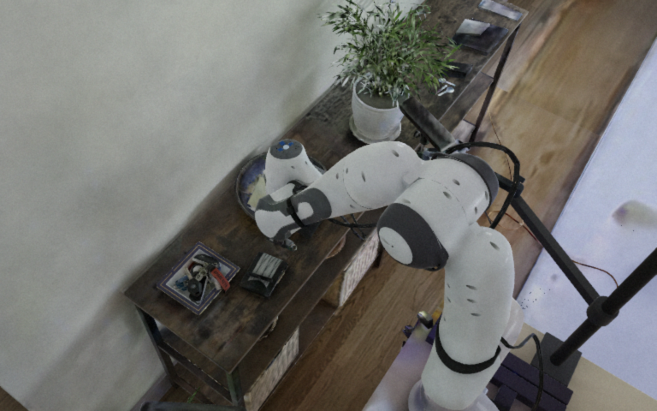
> Give an estimate of the distance between the spot at pixel (x=164, y=114) and the potted plant at (x=382, y=105). No need to be exact. Spell it out.
Sixty-eight centimetres.
> How much distance lies between the spot at pixel (x=562, y=220) and the spot at pixel (x=474, y=380), point to point? No need to be exact. Spell it out.
One hundred eighty-four centimetres.
> distance from the spot at pixel (x=383, y=306) to the spot at pixel (x=649, y=220)? No need to be exact. Spell it out.
One hundred thirty-four centimetres.
> What's the z-distance of the potted plant at (x=382, y=105) from the camera? No need to be exact. Spell it out.
One hundred seventy-two centimetres.
> Of the two, the spot at pixel (x=437, y=104) and the spot at pixel (x=164, y=114), which is closest to the camera?
The spot at pixel (x=164, y=114).
> From this vantage point, how far off is the spot at pixel (x=424, y=374)? No need to be exact. Spell it out.
One hundred four centimetres.
> Does the gap between the lens and the spot at pixel (x=383, y=306) exceed 400 centimetres? Yes or no?
No.
> Give the depth of the spot at pixel (x=649, y=220) relative to the camera. No need to be exact. Spell it out.
Two hundred sixty-seven centimetres.
